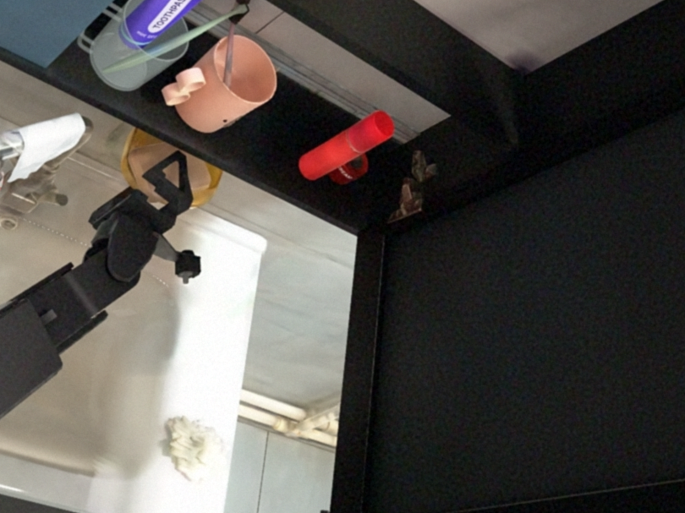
For the log: distance between the slim red bottle at (314, 168) and the white towel at (46, 142)? Answer in centimetres.
Answer: 32.4 cm
How far away from the viewer does the crumpled tissue at (200, 440) sit? Answer in centimetres.
Answer: 134.6 cm
How far is the green toothbrush at (183, 38) away from the crumpled tissue at (200, 440)? Answer in centimetres.
Answer: 58.2 cm
What's the as-the-crow-flies distance from the surface at (654, 237) to the pink cup at (189, 95)? Answer in centimetres.
Answer: 52.1 cm
